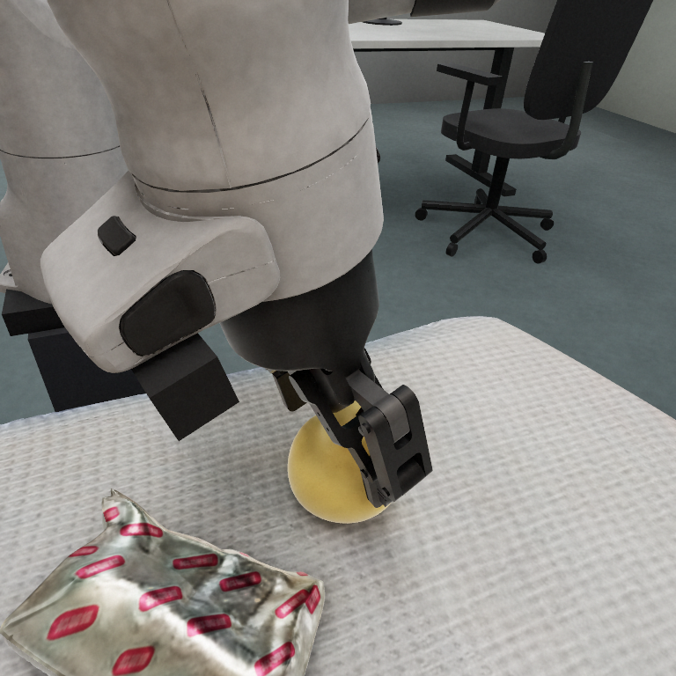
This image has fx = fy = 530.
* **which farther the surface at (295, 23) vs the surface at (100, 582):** The surface at (100, 582).
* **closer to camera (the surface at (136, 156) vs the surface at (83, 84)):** The surface at (136, 156).
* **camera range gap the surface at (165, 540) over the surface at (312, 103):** 15.0 cm.
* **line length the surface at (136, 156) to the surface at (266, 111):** 4.6 cm.
